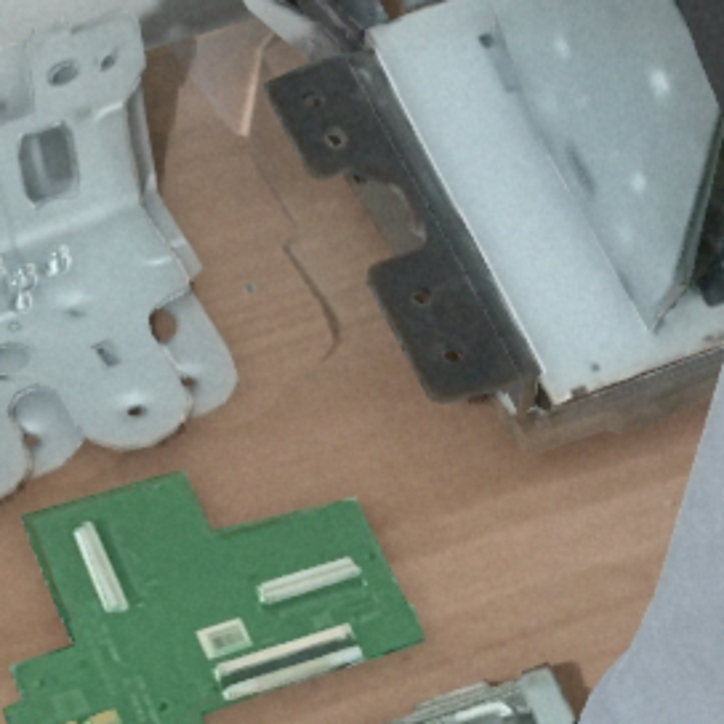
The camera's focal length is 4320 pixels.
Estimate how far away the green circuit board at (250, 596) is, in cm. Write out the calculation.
True size ≈ 10.4 cm
Opposite edges: (15, 681), (380, 550)
Apparent size = √((380 - 15)² + (681 - 550)²) = 388 px
Distance = focal length · true size / apparent size = 4320 · 10.4 / 388 = 115.8 cm
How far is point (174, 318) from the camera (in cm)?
120.9
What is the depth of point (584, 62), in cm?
113.0
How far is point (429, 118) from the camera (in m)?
1.184
